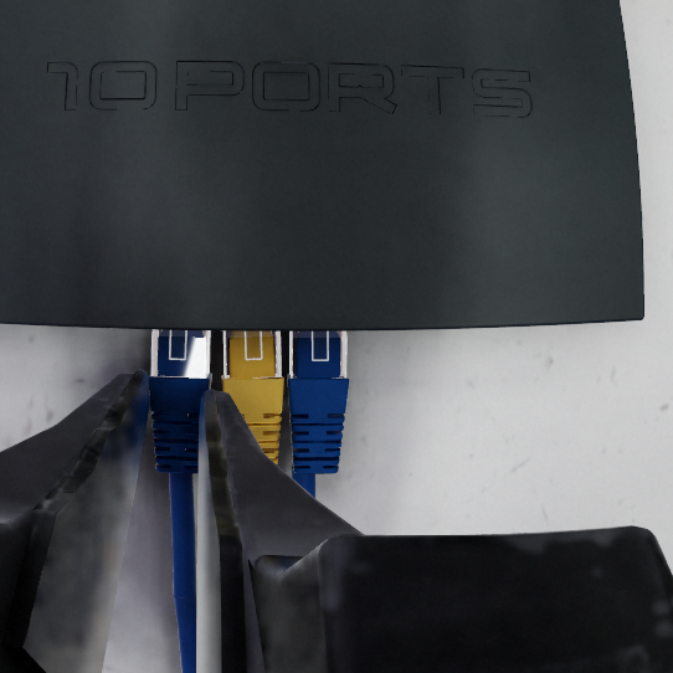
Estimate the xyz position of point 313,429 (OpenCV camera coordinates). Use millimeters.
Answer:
(-5, 20, 153)

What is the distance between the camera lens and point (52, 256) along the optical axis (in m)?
0.135

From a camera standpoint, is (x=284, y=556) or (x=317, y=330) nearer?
(x=284, y=556)

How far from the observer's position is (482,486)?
179mm

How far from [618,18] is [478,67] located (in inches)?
1.60

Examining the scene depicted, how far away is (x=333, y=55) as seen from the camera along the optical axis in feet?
0.462

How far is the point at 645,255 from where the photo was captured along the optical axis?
0.182m

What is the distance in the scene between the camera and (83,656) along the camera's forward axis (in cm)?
9.5

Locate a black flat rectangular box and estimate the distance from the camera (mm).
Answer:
(70,109), 133 mm

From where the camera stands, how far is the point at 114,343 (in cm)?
16.3

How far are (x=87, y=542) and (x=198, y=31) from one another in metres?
0.102

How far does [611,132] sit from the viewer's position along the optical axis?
0.496 ft

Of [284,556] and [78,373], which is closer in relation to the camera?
[284,556]

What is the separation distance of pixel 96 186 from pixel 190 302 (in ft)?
0.098

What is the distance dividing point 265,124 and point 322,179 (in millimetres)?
16

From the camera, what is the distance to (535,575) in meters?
0.036

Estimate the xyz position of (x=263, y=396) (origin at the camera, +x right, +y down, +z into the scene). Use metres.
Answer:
(-0.015, 0.013, 0.150)
